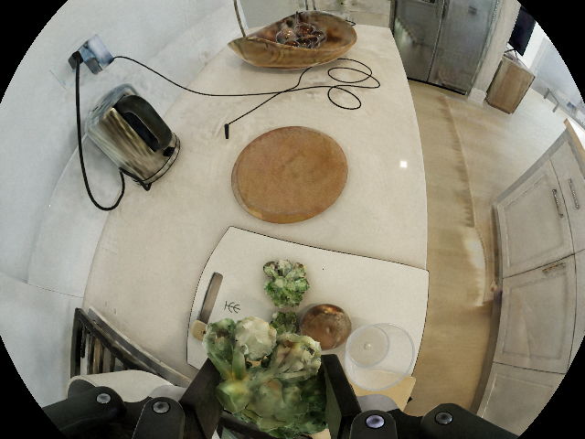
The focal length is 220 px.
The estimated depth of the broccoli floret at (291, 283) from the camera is 237 mm.
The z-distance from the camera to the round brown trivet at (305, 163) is 336 mm.
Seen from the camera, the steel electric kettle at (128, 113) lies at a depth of 257 mm.
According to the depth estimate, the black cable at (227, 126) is 394 mm from the camera.
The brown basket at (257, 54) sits 424 mm from the camera.
